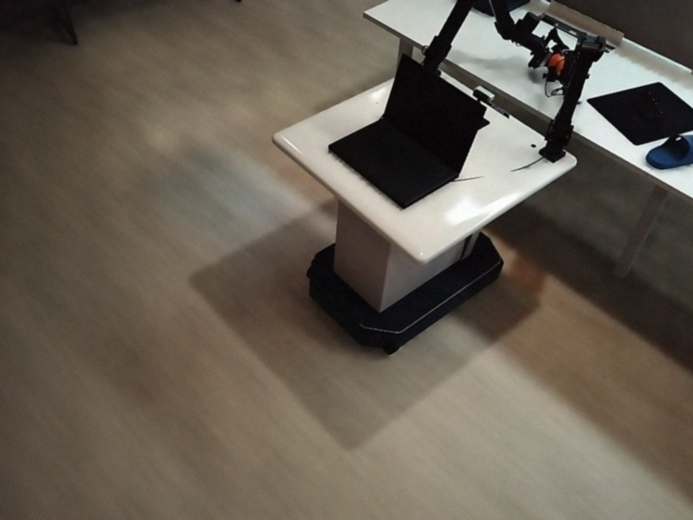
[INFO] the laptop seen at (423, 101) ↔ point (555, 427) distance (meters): 1.28
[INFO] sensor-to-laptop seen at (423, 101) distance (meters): 2.41
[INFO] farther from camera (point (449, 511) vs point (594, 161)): point (594, 161)
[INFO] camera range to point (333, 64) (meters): 4.18
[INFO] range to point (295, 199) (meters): 3.38
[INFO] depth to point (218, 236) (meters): 3.19
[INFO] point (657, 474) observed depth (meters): 2.53
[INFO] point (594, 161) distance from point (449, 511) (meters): 2.10
